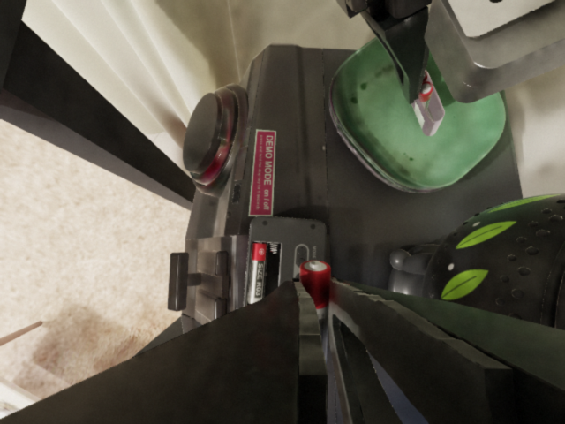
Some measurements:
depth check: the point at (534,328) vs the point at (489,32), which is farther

The point at (489,32)

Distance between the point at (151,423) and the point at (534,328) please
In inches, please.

1.6 inches

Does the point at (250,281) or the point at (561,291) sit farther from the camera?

The point at (250,281)

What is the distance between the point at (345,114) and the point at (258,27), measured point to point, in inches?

5.1 inches

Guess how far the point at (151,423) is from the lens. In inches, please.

0.6 inches

